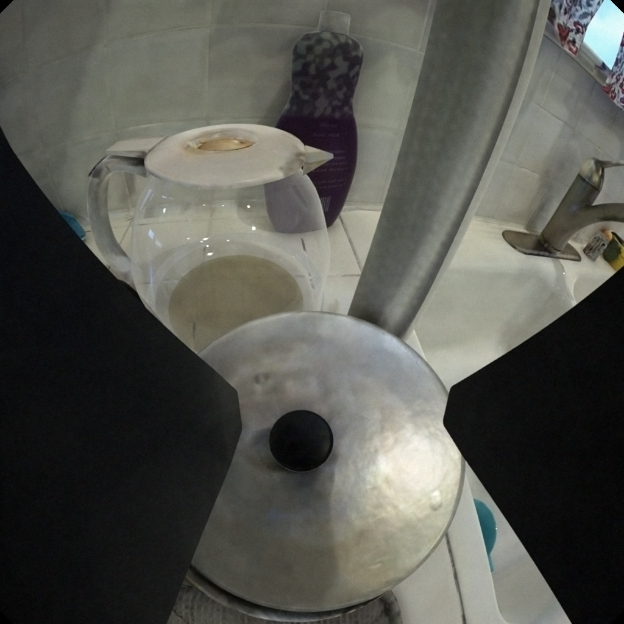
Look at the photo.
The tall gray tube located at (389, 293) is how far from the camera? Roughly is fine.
approximately 16 centimeters
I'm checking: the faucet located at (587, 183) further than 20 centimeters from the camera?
yes
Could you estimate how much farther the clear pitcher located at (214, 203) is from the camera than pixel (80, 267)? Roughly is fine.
approximately 12 centimeters
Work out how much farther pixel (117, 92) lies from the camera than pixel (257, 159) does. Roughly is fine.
approximately 7 centimeters
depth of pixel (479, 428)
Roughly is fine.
approximately 5 centimeters
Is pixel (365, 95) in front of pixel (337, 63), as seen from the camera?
no
